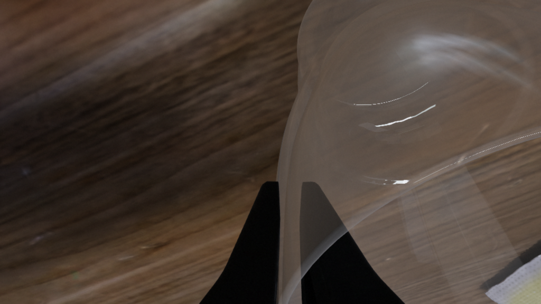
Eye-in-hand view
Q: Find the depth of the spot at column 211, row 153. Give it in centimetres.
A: 19.4 cm
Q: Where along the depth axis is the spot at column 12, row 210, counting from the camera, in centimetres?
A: 20.7 cm
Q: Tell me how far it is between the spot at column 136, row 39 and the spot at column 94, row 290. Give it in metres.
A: 0.156 m
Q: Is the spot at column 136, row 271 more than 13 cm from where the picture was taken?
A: Yes
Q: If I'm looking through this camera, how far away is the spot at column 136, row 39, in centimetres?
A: 15.7 cm
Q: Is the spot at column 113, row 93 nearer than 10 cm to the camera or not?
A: No
